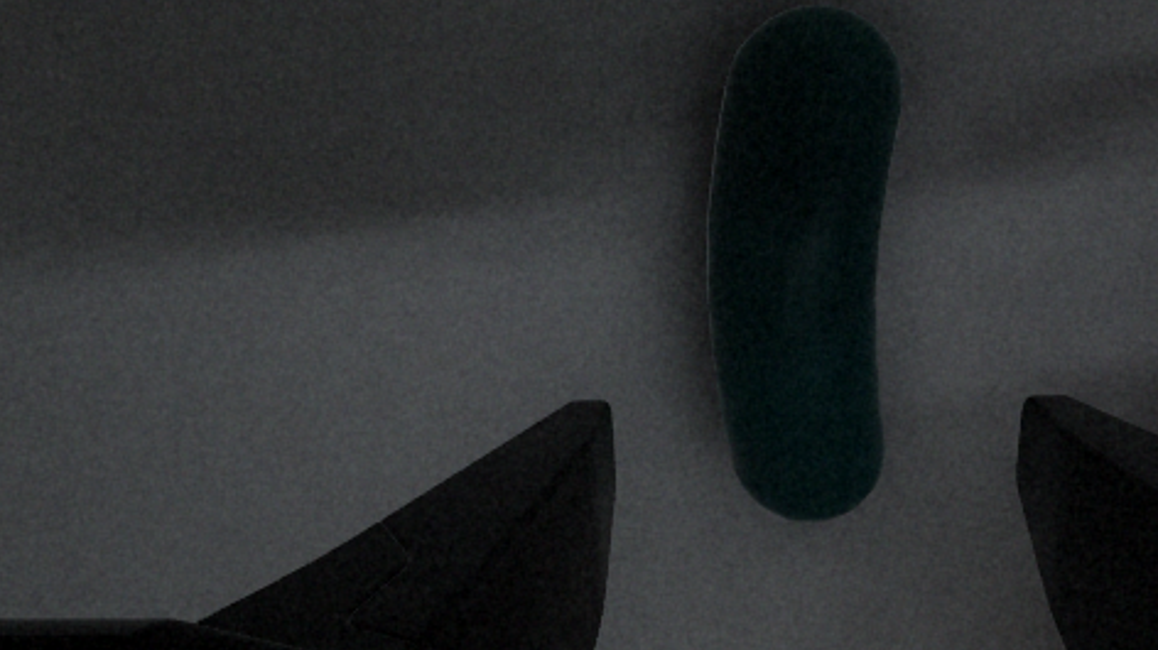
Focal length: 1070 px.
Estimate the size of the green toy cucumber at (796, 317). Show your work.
Physical size ≈ 7.2 cm
Edge pixels: (787, 519), (812, 5)
Size in pixels = √((812 - 787)² + (519 - 5)²) = 515 px
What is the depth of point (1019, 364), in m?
0.172
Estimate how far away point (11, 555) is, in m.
0.177
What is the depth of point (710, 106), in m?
0.153
